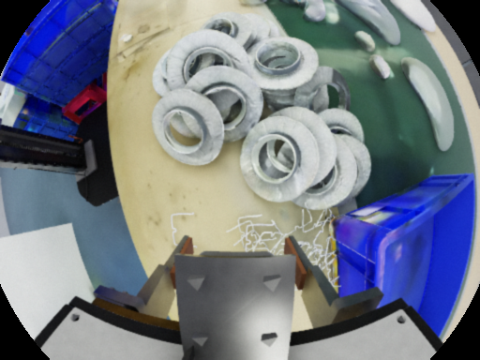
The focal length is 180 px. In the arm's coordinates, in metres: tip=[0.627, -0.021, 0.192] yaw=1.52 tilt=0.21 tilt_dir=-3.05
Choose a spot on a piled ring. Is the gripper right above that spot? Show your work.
Piled ring: pixel (285, 131)
Where the gripper would land: (242, 213)
Error right in the picture ≈ 0.062 m
Error up in the picture ≈ 0.123 m
Picture right, in the arm's axes = (cos(yaw), sin(yaw)) = (cos(1.52), sin(1.52)) = (0.051, 0.999)
Picture up, in the arm's axes = (-sin(yaw), cos(yaw)) = (-0.999, 0.051)
Move = error right · picture right + error up · picture up = 0.062 · (0.051, 0.999) + 0.123 · (-0.999, 0.051) = (-0.120, 0.068) m
Goal = tip + move = (0.627, -0.021) + (-0.120, 0.068) = (0.507, 0.047) m
Distance to move = √((-0.120)² + 0.068²) = 0.138 m
Lined up (within 0.02 m)? 0.138 ≥ 0.02, so no
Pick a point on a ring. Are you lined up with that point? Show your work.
Ring: pixel (179, 56)
Where the gripper would land: (242, 213)
Error right in the picture ≈ -0.088 m
Error up in the picture ≈ 0.231 m
Picture right, in the arm's axes = (cos(yaw), sin(yaw)) = (cos(1.52), sin(1.52)) = (0.051, 0.999)
Picture up, in the arm's axes = (-sin(yaw), cos(yaw)) = (-0.999, 0.051)
Move = error right · picture right + error up · picture up = -0.088 · (0.051, 0.999) + 0.231 · (-0.999, 0.051) = (-0.235, -0.076) m
Goal = tip + move = (0.627, -0.021) + (-0.235, -0.076) = (0.392, -0.097) m
Distance to move = √((-0.235)² + (-0.076)²) = 0.247 m
Lined up (within 0.02 m)? 0.247 ≥ 0.02, so no
